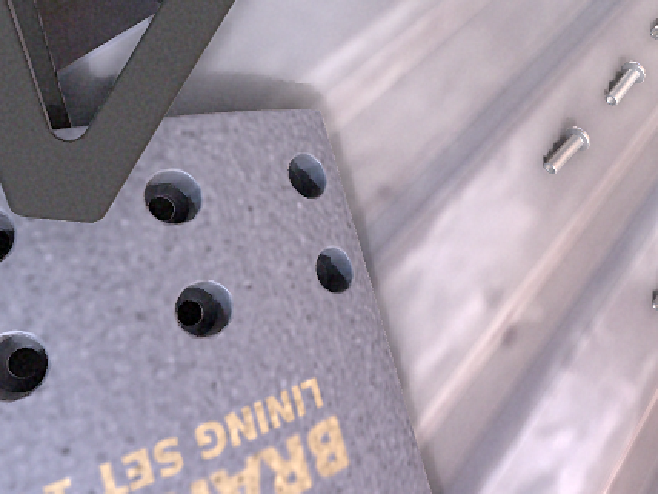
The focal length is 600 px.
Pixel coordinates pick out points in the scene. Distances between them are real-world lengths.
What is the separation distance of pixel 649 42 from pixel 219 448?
274 millimetres

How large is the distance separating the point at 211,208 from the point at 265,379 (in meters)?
0.048

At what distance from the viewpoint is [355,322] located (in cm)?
18.8

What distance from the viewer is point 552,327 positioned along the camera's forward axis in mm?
246

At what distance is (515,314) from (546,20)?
14.2 centimetres

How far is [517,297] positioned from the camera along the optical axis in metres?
0.235

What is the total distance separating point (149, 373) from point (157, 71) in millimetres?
76

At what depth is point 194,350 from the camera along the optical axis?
16.0 centimetres

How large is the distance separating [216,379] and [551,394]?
0.139 m

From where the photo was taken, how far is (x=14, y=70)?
0.107 m

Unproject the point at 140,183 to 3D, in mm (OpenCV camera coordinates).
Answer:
(-47, -16, 161)

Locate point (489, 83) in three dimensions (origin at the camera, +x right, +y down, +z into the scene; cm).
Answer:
(7.0, -7.1, 25.3)

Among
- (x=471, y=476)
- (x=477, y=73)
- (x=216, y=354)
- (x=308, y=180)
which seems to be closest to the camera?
(x=216, y=354)

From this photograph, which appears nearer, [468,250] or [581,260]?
[468,250]

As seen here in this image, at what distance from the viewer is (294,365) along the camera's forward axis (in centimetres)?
17.2

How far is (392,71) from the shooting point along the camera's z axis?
0.768 ft

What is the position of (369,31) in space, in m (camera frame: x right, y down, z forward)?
(0.016, -0.082, 0.226)

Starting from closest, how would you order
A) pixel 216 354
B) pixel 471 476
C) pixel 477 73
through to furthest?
pixel 216 354 → pixel 471 476 → pixel 477 73

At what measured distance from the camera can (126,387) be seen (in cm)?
15.4

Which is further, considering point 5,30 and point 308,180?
point 308,180

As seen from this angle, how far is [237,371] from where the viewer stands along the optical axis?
16.4cm

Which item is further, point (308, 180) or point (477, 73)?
point (477, 73)

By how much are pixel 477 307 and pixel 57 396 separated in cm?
14.1
